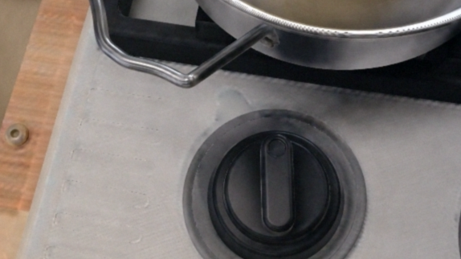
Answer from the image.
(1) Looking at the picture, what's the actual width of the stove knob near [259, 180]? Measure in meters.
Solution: 0.034 meters or so.
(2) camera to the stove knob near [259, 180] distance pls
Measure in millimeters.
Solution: The depth is 139 millimeters.
